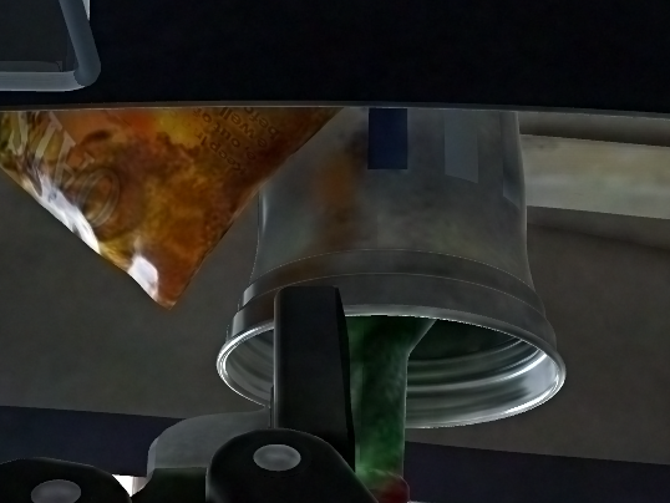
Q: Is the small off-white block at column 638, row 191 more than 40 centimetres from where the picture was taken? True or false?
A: true
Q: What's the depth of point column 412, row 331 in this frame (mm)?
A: 392
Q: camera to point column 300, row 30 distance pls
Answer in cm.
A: 28.4
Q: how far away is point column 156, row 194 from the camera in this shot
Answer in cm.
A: 36.8
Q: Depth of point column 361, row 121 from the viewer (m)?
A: 0.392
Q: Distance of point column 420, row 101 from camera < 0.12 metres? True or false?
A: false
